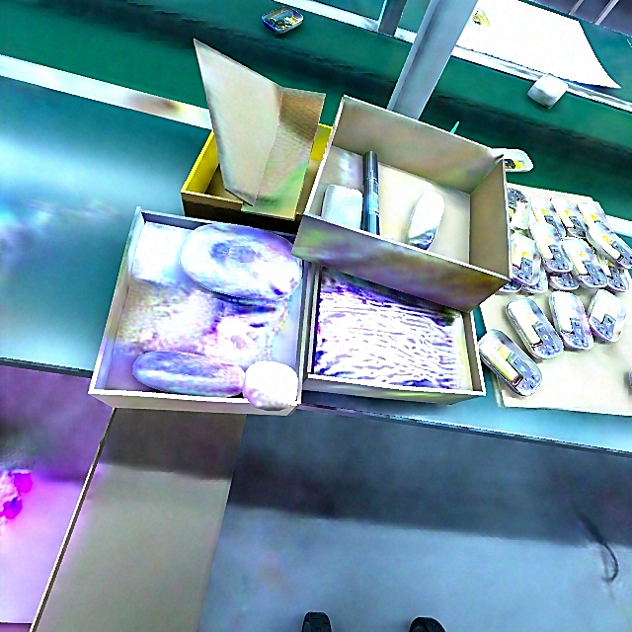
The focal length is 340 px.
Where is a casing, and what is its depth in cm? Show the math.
Pixel: (607, 319)
Opposite edges: (588, 308), (624, 323)
Size in the image = √((624 − 588)² + (323 − 308)²) = 39 px
Actual size ≈ 5.9 cm
Depth = focal length × actual size ÷ size in the image = 340 × 5.9 ÷ 39 = 51.4 cm
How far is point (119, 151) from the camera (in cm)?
45.7
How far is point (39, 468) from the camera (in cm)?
77.8
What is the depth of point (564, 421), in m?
0.428
